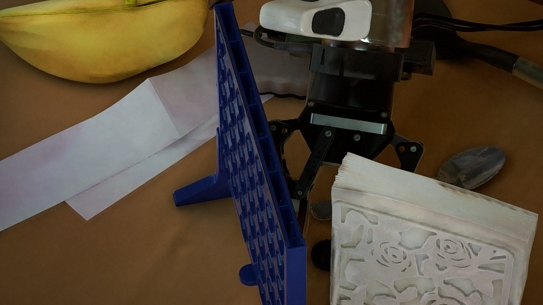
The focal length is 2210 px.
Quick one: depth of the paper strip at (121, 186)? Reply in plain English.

The range from the camera to the paper strip at (121, 186) is 6.5 ft.

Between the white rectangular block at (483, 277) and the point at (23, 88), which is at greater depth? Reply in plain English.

As for the white rectangular block at (483, 277) and the point at (23, 88), the farther away is the point at (23, 88).

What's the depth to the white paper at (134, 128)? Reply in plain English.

The white paper at (134, 128) is at a depth of 6.6 ft.

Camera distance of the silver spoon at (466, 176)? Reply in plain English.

The range from the camera to the silver spoon at (466, 176) is 6.5 ft.

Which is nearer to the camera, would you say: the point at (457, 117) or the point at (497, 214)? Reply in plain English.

Out of the point at (457, 117) and the point at (497, 214), closest to the camera is the point at (497, 214).

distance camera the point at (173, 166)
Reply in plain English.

The distance from the camera to the point at (173, 166) is 6.5 ft.

